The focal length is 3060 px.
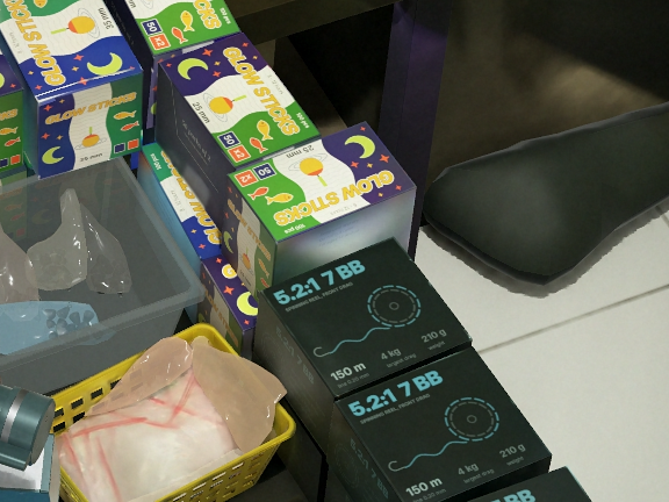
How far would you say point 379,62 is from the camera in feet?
10.032

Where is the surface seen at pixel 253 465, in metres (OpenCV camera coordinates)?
(-0.062, 0.166, 2.364)

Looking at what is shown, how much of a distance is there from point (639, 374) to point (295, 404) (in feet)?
2.853

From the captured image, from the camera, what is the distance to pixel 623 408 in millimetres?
3114

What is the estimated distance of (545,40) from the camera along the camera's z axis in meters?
3.114

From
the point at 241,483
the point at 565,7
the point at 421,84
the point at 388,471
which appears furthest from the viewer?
the point at 565,7

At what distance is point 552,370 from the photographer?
3139 millimetres

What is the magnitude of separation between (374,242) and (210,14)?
0.241m

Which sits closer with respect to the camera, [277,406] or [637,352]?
[277,406]

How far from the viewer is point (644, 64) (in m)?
3.223

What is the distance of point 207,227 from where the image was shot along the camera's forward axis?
2.449 metres

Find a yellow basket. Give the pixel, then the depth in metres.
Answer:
[283,420], 2.349 metres

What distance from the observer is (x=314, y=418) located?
232.1 centimetres

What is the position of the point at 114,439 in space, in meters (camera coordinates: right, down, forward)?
(-0.170, 0.146, 2.359)

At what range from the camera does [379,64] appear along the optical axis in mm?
3060

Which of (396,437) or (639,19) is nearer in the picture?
(396,437)

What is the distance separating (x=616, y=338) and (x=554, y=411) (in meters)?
0.121

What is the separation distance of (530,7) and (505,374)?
377 millimetres
